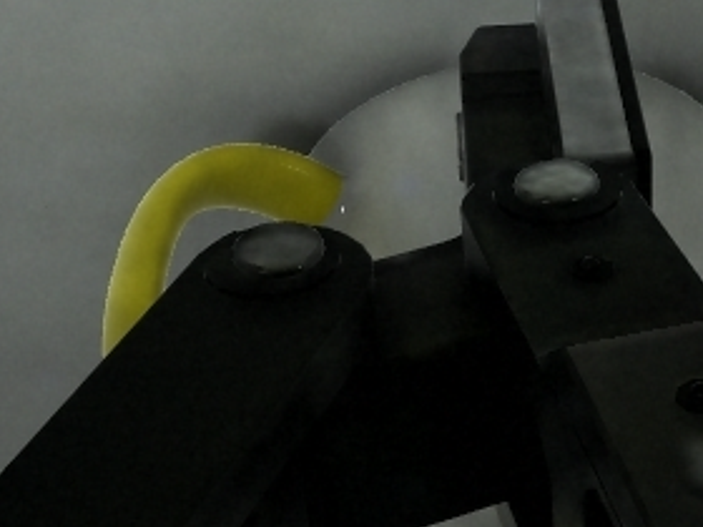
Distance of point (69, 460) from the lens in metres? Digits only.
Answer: 0.105
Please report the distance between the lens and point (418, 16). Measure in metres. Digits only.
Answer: 0.316
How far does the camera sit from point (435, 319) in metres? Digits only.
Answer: 0.123
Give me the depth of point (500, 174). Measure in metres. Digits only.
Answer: 0.126
